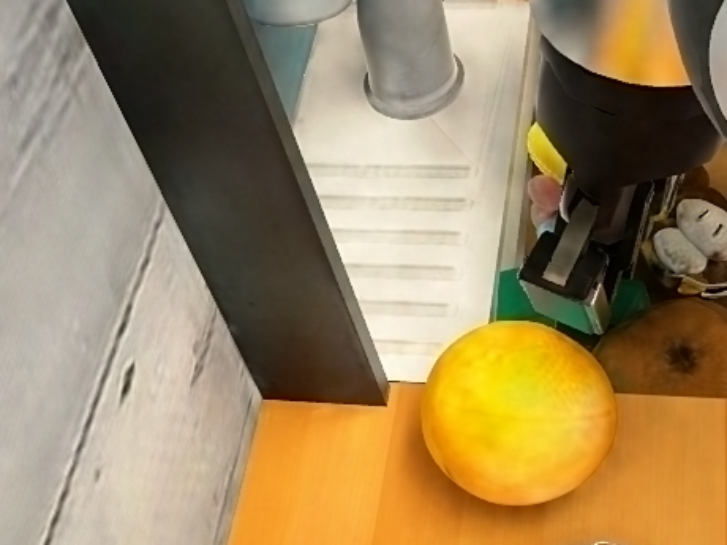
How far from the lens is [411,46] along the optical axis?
51.6 cm

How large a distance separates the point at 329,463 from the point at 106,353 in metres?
0.131

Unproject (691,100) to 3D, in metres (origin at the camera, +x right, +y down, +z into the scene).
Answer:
(0.111, -0.058, 0.406)

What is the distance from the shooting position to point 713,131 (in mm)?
425

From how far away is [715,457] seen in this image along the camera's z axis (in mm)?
417

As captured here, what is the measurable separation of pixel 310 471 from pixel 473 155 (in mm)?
164

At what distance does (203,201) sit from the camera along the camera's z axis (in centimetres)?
37.1

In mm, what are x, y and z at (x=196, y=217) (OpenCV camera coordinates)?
(-52, -17, 378)

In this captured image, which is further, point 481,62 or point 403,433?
point 481,62

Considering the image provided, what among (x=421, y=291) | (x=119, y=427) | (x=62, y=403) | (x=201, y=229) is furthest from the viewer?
(x=421, y=291)

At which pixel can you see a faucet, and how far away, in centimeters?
[425, 71], 52.8 centimeters

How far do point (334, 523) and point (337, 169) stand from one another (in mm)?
172

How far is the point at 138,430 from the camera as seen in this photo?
35.8cm

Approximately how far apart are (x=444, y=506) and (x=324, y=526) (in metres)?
0.044

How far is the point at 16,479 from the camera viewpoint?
29.2 cm

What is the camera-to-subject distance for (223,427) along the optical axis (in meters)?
0.426

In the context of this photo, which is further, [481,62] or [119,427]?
[481,62]

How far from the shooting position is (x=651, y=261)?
55.5 centimetres
